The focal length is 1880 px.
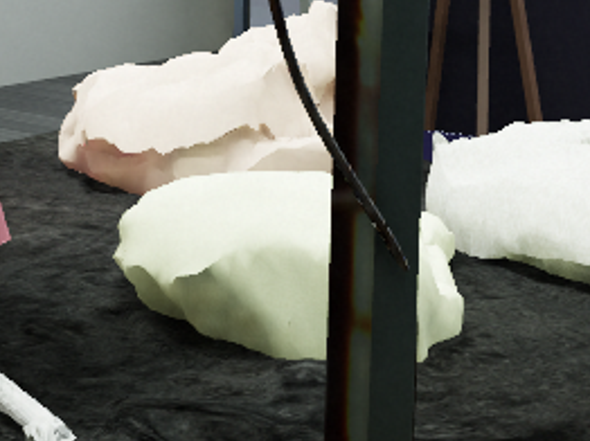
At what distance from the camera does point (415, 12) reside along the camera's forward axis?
2.049 ft

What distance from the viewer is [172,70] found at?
117.8 cm

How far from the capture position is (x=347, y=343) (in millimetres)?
650

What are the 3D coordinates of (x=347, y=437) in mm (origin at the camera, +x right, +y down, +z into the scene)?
(18, 75, 658)

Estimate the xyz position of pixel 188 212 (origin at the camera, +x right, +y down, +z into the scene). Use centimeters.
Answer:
(-5.2, -0.4, 91.3)

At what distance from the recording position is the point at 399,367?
2.145 ft

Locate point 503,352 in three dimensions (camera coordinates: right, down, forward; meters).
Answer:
(0.096, 0.061, 0.887)

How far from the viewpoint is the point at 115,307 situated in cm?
93.1

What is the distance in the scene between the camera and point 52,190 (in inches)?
46.55

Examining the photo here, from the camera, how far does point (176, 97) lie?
3.801ft

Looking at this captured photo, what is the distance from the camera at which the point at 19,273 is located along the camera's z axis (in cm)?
99.3

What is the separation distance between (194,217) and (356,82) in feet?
0.95

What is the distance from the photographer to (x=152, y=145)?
3.782 feet

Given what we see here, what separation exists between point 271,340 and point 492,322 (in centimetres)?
12.7

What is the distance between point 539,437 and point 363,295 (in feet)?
0.54
